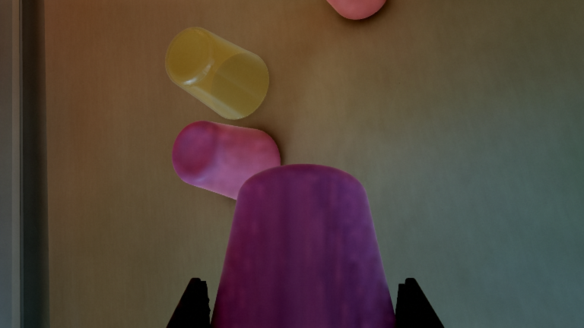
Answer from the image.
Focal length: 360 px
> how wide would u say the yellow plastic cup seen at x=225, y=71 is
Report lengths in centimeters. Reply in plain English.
6 centimeters wide.
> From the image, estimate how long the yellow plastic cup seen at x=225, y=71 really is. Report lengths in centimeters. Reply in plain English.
I make the yellow plastic cup seen at x=225, y=71 about 10 centimeters.
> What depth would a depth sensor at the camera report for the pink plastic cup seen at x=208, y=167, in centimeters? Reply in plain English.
29 centimeters, roughly.
